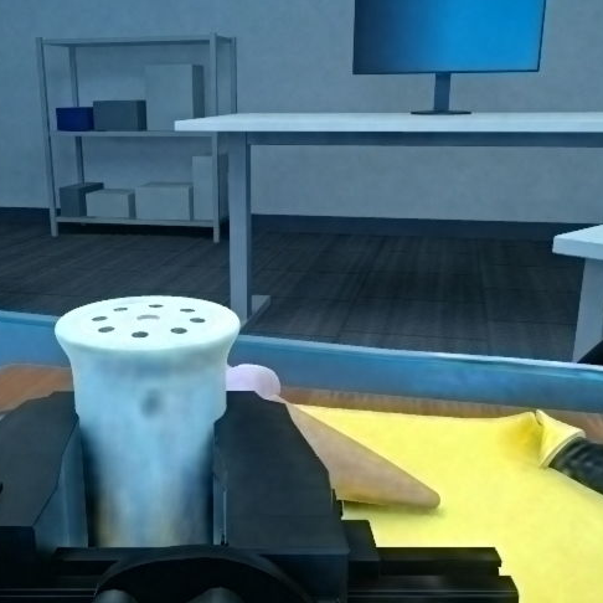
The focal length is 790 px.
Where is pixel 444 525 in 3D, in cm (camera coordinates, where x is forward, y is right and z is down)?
(22.1, 4.0, 6.3)

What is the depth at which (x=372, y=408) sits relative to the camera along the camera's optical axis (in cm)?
30.7

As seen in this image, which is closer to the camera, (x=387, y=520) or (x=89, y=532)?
(x=89, y=532)

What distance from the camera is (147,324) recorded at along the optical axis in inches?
4.81

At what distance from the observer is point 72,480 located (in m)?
0.117

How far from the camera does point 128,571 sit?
0.276 feet

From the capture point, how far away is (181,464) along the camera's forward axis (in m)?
0.121

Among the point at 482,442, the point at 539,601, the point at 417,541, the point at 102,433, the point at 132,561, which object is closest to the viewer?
the point at 132,561

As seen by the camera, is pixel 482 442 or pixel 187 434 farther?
pixel 482 442

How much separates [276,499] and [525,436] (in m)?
0.192

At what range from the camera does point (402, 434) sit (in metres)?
0.279

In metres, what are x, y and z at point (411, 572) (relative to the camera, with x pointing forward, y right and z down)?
(0.104, 0.014, 0.036)

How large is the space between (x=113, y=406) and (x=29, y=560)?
0.028m

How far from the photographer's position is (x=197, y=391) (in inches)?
4.71

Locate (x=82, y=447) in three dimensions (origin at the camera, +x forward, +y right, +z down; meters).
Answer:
(0.124, -0.035, 0.023)

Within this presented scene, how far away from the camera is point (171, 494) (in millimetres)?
121

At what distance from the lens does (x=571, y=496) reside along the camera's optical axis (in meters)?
0.239

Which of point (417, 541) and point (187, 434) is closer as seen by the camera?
point (187, 434)

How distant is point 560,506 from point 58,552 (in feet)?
0.563

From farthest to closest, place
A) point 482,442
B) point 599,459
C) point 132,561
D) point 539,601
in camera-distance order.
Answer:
point 482,442, point 599,459, point 539,601, point 132,561

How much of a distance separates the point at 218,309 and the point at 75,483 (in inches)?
1.43
